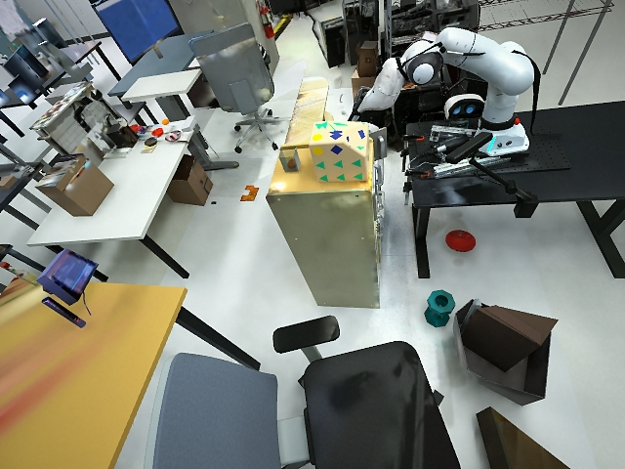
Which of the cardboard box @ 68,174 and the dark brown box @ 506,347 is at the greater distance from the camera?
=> cardboard box
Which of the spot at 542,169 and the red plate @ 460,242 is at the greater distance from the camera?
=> red plate @ 460,242
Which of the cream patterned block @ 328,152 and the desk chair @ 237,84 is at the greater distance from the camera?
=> desk chair
